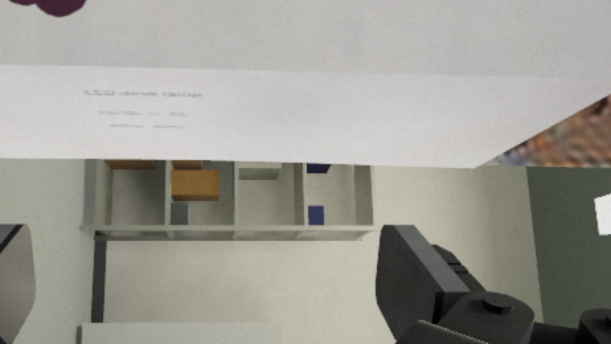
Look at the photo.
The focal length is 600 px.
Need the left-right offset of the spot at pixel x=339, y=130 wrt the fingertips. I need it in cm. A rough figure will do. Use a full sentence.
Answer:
Compared with the fingertips, the spot at pixel x=339, y=130 sits off to the side by 4 centimeters right.
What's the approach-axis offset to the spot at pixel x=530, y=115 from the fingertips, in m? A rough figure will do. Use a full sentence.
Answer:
The along-axis distance from the fingertips to the spot at pixel x=530, y=115 works out to 0.01 meters.
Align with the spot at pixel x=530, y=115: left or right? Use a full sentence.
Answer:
To bring the tool in line with the spot at pixel x=530, y=115, nudge it right.
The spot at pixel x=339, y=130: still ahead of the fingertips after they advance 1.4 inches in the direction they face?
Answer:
No
